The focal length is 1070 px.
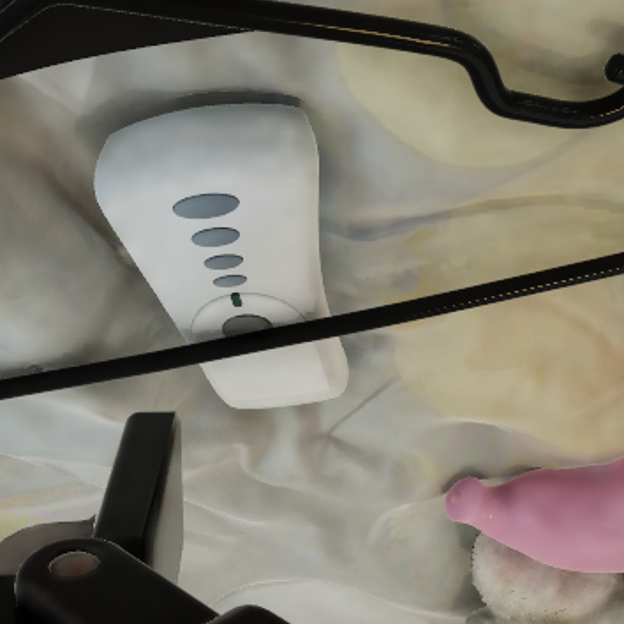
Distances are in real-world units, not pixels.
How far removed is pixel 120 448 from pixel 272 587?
0.43 m

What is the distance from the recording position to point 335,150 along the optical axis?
30.8cm

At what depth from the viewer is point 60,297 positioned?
322 millimetres

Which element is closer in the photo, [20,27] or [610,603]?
[20,27]

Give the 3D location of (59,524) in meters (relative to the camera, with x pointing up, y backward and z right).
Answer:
(-0.025, -0.127, -0.030)

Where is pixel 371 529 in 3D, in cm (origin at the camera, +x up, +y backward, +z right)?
(-9.7, -48.0, 2.6)

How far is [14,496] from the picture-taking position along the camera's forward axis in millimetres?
455

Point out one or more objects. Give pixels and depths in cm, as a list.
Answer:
- white remote control (201, 222): 28.9 cm

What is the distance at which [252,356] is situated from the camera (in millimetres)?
336

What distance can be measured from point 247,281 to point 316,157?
1.73 inches

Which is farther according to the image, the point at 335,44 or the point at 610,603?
the point at 610,603

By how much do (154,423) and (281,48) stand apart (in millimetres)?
150

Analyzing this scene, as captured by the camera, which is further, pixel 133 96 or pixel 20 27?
pixel 133 96

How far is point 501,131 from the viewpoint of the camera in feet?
0.93

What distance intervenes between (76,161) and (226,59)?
6.3 centimetres

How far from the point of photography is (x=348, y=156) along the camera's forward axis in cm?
30.8

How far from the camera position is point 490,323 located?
0.36 m

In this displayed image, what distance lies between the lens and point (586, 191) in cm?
31.4
